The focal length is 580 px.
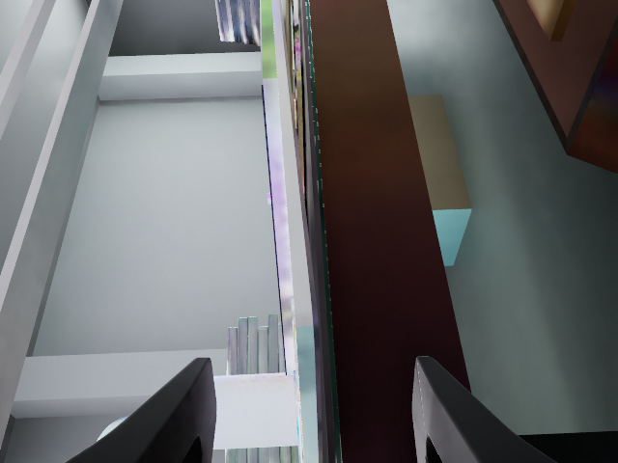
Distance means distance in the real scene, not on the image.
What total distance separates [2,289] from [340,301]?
3.230ft

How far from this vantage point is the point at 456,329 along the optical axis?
14.5 cm

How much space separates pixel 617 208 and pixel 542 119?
0.49m

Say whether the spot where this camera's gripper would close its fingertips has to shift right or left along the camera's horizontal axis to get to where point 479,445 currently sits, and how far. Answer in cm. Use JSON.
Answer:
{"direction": "right", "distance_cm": 2.1}

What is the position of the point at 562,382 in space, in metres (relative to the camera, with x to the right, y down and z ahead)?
(0.736, 0.439, 1.694)

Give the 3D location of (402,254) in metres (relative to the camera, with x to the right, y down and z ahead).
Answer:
(0.025, 0.006, 0.159)

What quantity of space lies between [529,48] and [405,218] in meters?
0.11

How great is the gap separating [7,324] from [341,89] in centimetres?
95.3

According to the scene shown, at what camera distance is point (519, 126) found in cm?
194.2

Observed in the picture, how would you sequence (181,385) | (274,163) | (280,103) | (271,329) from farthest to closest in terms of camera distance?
(271,329)
(274,163)
(280,103)
(181,385)

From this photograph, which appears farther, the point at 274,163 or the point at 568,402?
the point at 568,402

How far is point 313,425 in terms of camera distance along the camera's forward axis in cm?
11.8

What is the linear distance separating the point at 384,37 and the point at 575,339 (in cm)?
159.4

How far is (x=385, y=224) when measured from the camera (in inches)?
6.49

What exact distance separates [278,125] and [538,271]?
1.80 m

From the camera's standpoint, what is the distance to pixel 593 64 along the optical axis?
0.22 meters

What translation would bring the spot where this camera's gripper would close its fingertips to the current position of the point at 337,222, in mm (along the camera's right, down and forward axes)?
(7, -32, 51)

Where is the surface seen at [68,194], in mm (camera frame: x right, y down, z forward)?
(-518, -80, 1255)

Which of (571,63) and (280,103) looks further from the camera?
(571,63)

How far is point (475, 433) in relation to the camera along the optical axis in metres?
0.08

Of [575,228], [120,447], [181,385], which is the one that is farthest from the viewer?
[575,228]

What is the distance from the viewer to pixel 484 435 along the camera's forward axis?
7.7cm

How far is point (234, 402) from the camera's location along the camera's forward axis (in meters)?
0.47

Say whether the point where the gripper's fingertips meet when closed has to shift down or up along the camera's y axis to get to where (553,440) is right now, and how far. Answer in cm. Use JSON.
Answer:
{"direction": "down", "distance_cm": 13.4}

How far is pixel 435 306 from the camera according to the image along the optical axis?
0.488 ft

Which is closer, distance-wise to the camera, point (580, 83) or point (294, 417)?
point (580, 83)

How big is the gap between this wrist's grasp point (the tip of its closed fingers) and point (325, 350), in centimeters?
3.7
